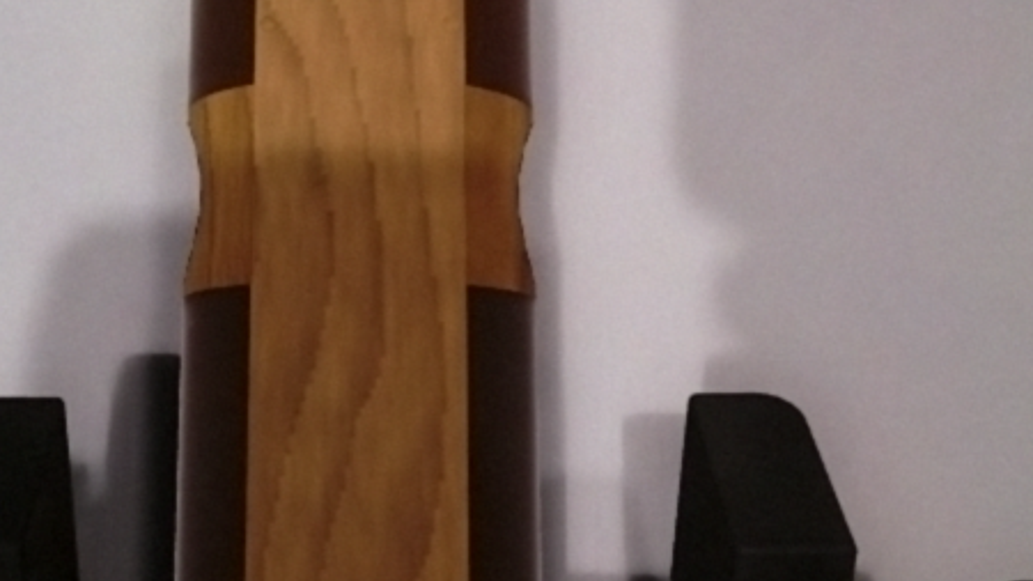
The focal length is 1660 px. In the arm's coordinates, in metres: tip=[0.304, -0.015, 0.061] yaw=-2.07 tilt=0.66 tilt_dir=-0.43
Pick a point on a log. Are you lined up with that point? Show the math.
Log: pixel (331, 198)
Where the gripper would land if it went straight down: (378, 490)
Error right in the picture ≈ -0.004 m
Error up in the picture ≈ 0.022 m
Picture right, in the arm's axes = (cos(yaw), sin(yaw)) = (cos(-2.07), sin(-2.07)) = (-0.479, -0.878)
Picture up, in the arm's axes = (-sin(yaw), cos(yaw)) = (0.878, -0.479)
Move = error right · picture right + error up · picture up = -0.004 · (-0.479, -0.878) + 0.022 · (0.878, -0.479) = (0.021, -0.007) m
Goal = tip + move = (0.304, -0.015) + (0.021, -0.007) = (0.325, -0.022) m
Distance to move = √(0.021² + (-0.007)²) = 0.022 m
Lined up (within 0.02 m)? 0.022 ≥ 0.02, so no
